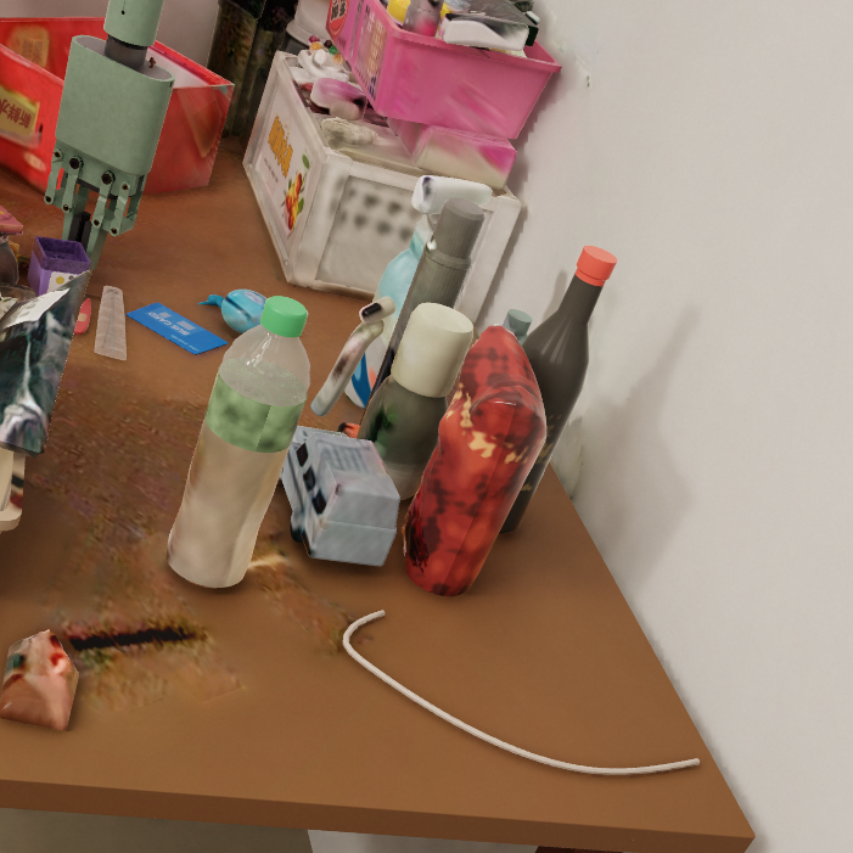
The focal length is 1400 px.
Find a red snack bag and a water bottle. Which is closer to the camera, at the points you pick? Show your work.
Red snack bag: pixel (450, 553), depth: about 112.5 cm
Water bottle: pixel (207, 537), depth: about 102.0 cm
Depths: 102.0 < 112.5
Answer: water bottle
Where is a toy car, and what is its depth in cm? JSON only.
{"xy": [331, 466], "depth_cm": 110.1}
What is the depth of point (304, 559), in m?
1.129
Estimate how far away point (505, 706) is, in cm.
105.9
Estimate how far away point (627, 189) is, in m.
1.374
